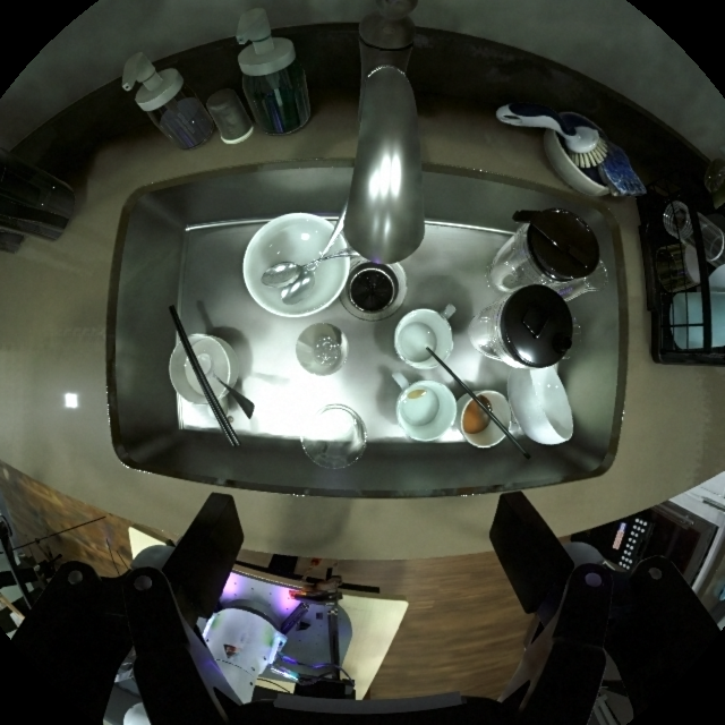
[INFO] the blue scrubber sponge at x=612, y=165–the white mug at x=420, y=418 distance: 49.0 centimetres.
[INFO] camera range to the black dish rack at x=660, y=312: 30.0 centimetres.
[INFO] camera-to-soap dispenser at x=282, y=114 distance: 26.3 centimetres.
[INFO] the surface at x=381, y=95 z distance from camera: 12.6 centimetres.
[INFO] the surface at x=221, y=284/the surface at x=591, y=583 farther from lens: The surface at x=221, y=284.
